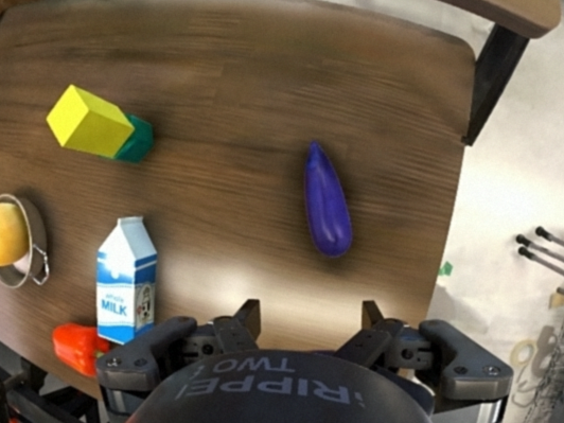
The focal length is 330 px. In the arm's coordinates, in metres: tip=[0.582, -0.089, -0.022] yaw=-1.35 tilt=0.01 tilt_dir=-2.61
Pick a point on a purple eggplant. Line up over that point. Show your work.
Purple eggplant: pixel (322, 215)
Spot straight below the gripper: (311, 284)
Offset right in the picture ~ 0.008 m
Offset up in the picture ~ 0.058 m
Picture right, in the arm's axes = (cos(yaw), sin(yaw)) = (cos(-1.35), sin(-1.35)) = (0.219, -0.976)
Picture up, in the arm's axes = (-sin(yaw), cos(yaw)) = (0.976, 0.219)
Move = offset right * picture right + offset up * picture up = 0.008 * (0.219, -0.976) + 0.058 * (0.976, 0.219) = (0.058, 0.005) m
Target = tip + move = (0.582, -0.089) + (0.058, 0.005) = (0.640, -0.084) m
Distance to move = sqrt(0.058**2 + 0.005**2) = 0.058 m
Lined up to begin with (within 0.02 m)? 0.058 >= 0.02, so no
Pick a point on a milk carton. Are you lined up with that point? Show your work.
Milk carton: pixel (130, 278)
Spot straight below the gripper: (311, 284)
Offset right in the picture ~ -0.142 m
Offset up in the picture ~ 0.008 m
Picture right, in the arm's axes = (cos(yaw), sin(yaw)) = (cos(-1.35), sin(-1.35)) = (0.219, -0.976)
Picture up, in the arm's axes = (-sin(yaw), cos(yaw)) = (0.976, 0.219)
Move = offset right * picture right + offset up * picture up = -0.142 * (0.219, -0.976) + 0.008 * (0.976, 0.219) = (-0.023, 0.140) m
Target = tip + move = (0.582, -0.089) + (-0.023, 0.140) = (0.559, 0.051) m
Distance to move = sqrt((-0.023)**2 + 0.140**2) = 0.142 m
Lined up (within 0.02 m)? 0.142 >= 0.02, so no
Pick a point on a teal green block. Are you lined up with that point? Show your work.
Teal green block: pixel (141, 147)
Spot straight below the gripper: (311, 284)
Offset right in the picture ~ -0.142 m
Offset up in the picture ~ 0.114 m
Picture right, in the arm's axes = (cos(yaw), sin(yaw)) = (cos(-1.35), sin(-1.35)) = (0.219, -0.976)
Picture up, in the arm's axes = (-sin(yaw), cos(yaw)) = (0.976, 0.219)
Move = offset right * picture right + offset up * picture up = -0.142 * (0.219, -0.976) + 0.114 * (0.976, 0.219) = (0.080, 0.164) m
Target = tip + move = (0.582, -0.089) + (0.080, 0.164) = (0.662, 0.075) m
Distance to move = sqrt(0.080**2 + 0.164**2) = 0.182 m
Lined up (within 0.02 m)? 0.182 >= 0.02, so no
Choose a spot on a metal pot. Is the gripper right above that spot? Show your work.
Metal pot: pixel (15, 275)
Spot straight below the gripper: (311, 284)
Offset right in the picture ~ -0.338 m
Offset up in the picture ~ -0.011 m (measured parallel to the ground, though from here the point appears above the landing spot)
Picture right, in the arm's axes = (cos(yaw), sin(yaw)) = (cos(-1.35), sin(-1.35)) = (0.219, -0.976)
Picture up, in the arm's axes = (-sin(yaw), cos(yaw)) = (0.976, 0.219)
Move = offset right * picture right + offset up * picture up = -0.338 * (0.219, -0.976) + (-0.011) * (0.976, 0.219) = (-0.085, 0.327) m
Target = tip + move = (0.582, -0.089) + (-0.085, 0.327) = (0.497, 0.238) m
Distance to move = sqrt((-0.085)**2 + 0.327**2) = 0.338 m
Lined up (within 0.02 m)? 0.338 >= 0.02, so no
